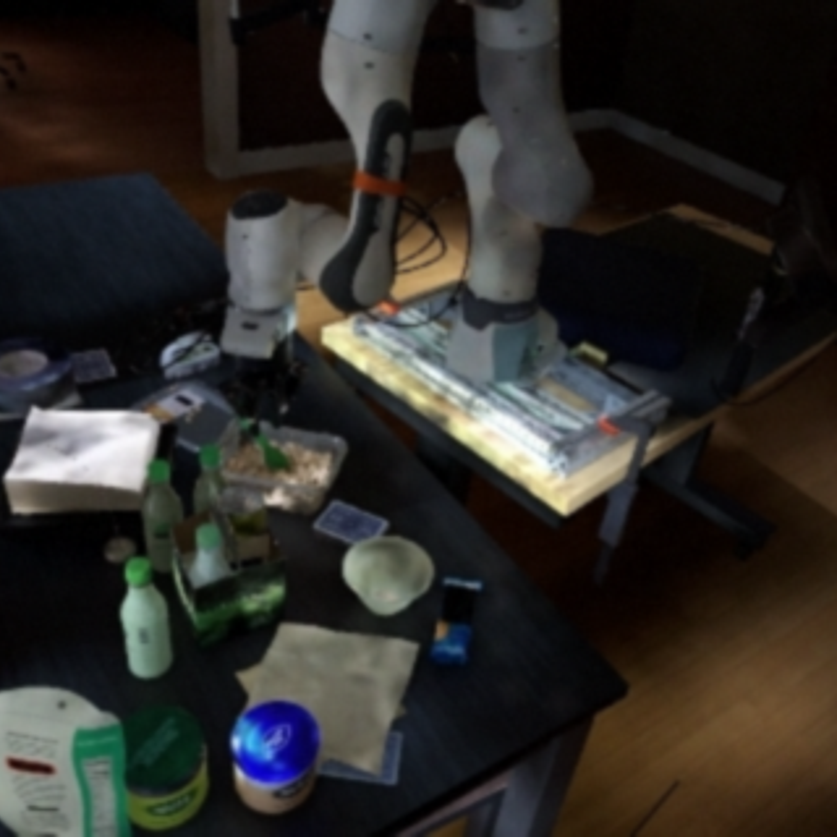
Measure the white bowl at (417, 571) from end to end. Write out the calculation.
Real size ≈ 10.4 cm
Endpoints: (358, 541), (415, 598)
Size in the image = √((415 − 358)² + (598 − 541)²) = 81 px
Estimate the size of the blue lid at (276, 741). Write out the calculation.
Real size ≈ 8.9 cm
Endpoints: (230, 741), (318, 741)
Size in the image = 318 − 230 = 88 px
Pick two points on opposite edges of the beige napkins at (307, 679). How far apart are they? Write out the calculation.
Real size ≈ 16.6 cm
Endpoints: (261, 664), (394, 709)
Size in the image = √((394 − 261)² + (709 − 664)²) = 140 px
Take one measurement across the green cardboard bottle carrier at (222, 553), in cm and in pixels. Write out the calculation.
Real size ≈ 16.2 cm
Endpoints: (206, 509), (251, 632)
Size in the image = √((251 − 206)² + (632 − 509)²) = 131 px
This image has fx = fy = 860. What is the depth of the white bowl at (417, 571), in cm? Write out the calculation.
Depth = focal length × real size / size in the image = 860 × 10.4 / 81 = 110.4 cm
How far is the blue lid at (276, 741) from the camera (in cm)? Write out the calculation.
Depth = focal length × real size / size in the image = 860 × 8.9 / 88 = 87.0 cm
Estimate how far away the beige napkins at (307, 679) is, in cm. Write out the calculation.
Depth = focal length × real size / size in the image = 860 × 16.6 / 140 = 102.0 cm
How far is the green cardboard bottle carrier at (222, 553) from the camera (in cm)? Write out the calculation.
Depth = focal length × real size / size in the image = 860 × 16.2 / 131 = 106.4 cm
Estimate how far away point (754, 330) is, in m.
0.92
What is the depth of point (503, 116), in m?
1.15
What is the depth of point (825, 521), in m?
2.53
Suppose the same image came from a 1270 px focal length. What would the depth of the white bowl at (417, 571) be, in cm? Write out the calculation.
Depth = focal length × real size / size in the image = 1270 × 10.4 / 81 = 163.1 cm
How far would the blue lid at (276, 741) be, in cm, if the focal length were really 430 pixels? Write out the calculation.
Depth = focal length × real size / size in the image = 430 × 8.9 / 88 = 43.5 cm
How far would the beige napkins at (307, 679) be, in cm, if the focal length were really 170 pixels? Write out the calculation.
Depth = focal length × real size / size in the image = 170 × 16.6 / 140 = 20.2 cm
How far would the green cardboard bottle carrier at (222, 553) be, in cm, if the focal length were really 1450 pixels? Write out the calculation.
Depth = focal length × real size / size in the image = 1450 × 16.2 / 131 = 179.3 cm
